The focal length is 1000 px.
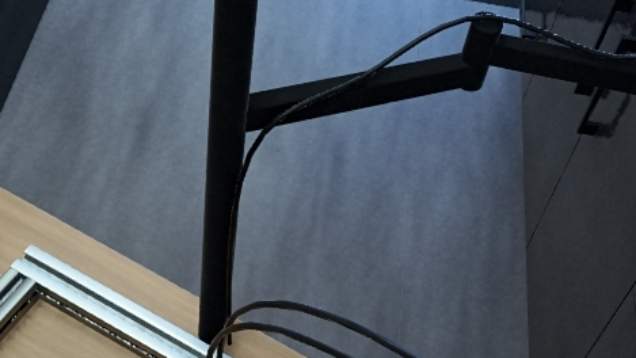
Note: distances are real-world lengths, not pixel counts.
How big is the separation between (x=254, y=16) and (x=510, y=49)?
254 millimetres

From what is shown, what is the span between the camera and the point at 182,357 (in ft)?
3.493

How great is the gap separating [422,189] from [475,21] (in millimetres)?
1424

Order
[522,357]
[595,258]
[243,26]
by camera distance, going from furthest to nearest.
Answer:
[522,357]
[595,258]
[243,26]

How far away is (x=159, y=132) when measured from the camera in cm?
228.6

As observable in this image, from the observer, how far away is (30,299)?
111.8cm

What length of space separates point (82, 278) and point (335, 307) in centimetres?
100.4

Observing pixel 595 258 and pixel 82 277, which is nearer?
pixel 82 277

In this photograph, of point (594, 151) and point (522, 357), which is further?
point (522, 357)

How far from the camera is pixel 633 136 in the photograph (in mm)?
1489

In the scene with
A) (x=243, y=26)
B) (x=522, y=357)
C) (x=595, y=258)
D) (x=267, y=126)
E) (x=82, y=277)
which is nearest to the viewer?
(x=243, y=26)

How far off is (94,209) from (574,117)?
1.006 metres

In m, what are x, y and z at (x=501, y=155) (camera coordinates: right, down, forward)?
(0.434, -0.056, 2.362)

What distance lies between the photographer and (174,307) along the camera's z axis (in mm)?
1141

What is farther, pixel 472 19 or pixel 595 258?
pixel 595 258

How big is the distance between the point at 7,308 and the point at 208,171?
332mm

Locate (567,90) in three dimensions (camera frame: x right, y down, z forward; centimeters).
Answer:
(48.3, -17.2, 192.2)

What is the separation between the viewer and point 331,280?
209.5 cm

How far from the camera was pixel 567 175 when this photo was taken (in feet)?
5.999

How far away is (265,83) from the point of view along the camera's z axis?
2.417 m

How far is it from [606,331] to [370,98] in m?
0.776

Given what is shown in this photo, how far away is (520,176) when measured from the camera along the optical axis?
2327 millimetres

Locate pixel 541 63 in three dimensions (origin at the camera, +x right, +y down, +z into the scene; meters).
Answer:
(0.198, -0.103, 0.880)
